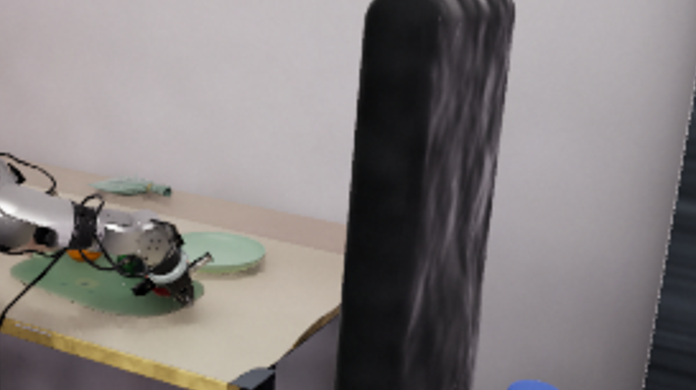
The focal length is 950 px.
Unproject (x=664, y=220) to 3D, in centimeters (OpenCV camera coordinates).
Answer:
(57.3, 4.6, 174.9)

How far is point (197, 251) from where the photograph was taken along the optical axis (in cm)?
173.2

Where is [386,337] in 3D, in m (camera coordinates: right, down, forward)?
(0.043, 0.161, 1.081)

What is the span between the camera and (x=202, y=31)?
6.697ft

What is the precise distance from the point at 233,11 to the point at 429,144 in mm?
1060

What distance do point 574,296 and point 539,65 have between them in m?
0.449

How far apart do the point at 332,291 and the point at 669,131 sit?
26.28 inches

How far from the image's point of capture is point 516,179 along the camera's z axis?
1840 mm

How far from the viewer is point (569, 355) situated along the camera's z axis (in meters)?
1.872

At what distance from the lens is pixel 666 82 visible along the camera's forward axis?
1698mm

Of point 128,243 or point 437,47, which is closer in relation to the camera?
point 437,47

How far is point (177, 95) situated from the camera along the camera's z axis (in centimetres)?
209.9

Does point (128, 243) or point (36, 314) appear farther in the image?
point (36, 314)

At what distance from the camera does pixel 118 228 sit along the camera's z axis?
1.269 meters

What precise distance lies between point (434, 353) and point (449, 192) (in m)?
0.198

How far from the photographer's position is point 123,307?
144.8 centimetres

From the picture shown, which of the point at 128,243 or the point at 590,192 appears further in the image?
the point at 590,192
